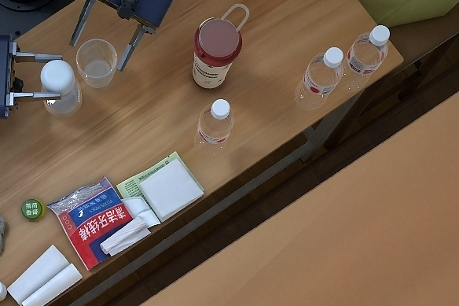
Could you tell me the width of the white tissue pack located at <183, 190>?
Answer: about 0.09 metres
Measure the width of the clear drinking cup located at <100, 69> from the image.
Answer: about 0.08 metres
Looking at this photo, what's the depth of the white tissue pack located at <183, 190>?
Answer: about 1.69 metres
